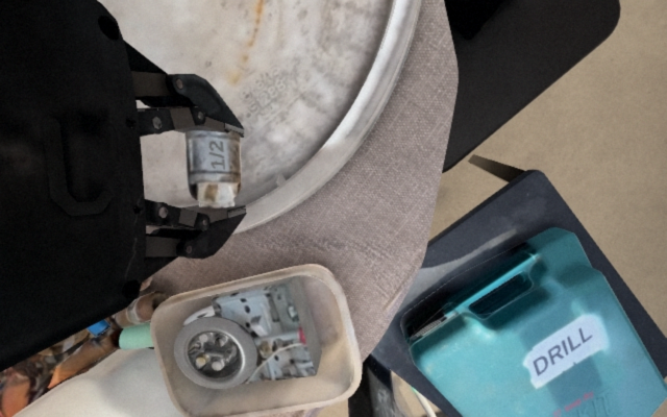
<question>Is the plastic box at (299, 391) to the gripper's left or to its right?</question>
<answer>right</answer>
<question>What's the approach distance from the fingertips to the plastic box?</question>
<answer>about 0.7 inches</answer>
<question>Give the depth of the drain strainer relative to the camera.</question>
<answer>about 8.2 inches</answer>
<question>How far do you have to raise or lower the gripper, in its own frame, to point straight at the drain strainer?</question>
<answer>down: 6.1 inches</answer>
